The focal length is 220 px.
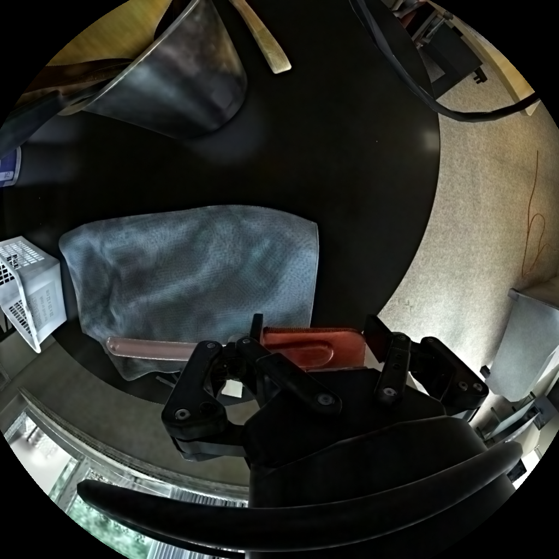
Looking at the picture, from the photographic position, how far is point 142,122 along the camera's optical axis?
0.127 m

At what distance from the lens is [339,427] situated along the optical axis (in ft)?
0.200

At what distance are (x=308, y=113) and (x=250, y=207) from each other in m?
0.126

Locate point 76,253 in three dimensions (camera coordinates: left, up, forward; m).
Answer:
(0.343, 0.044, 0.254)

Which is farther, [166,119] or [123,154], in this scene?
[123,154]

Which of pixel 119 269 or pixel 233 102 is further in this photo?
pixel 119 269

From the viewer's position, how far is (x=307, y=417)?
66 mm

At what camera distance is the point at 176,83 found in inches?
3.73

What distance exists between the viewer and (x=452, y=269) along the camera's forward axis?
976mm

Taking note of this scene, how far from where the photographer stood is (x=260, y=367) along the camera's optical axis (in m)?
0.091

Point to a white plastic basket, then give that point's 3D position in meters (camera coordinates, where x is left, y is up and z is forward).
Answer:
(48, 297), at (0.462, -0.035, 0.259)

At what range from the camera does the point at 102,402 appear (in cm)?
65.5

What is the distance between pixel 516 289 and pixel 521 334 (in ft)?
1.204

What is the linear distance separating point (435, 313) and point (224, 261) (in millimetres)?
1327

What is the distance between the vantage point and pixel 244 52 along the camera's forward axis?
0.527 feet

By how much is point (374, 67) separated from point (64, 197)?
1.694ft

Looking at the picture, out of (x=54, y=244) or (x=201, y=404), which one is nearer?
(x=201, y=404)

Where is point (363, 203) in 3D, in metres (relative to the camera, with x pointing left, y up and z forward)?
(-0.094, 0.085, 0.223)
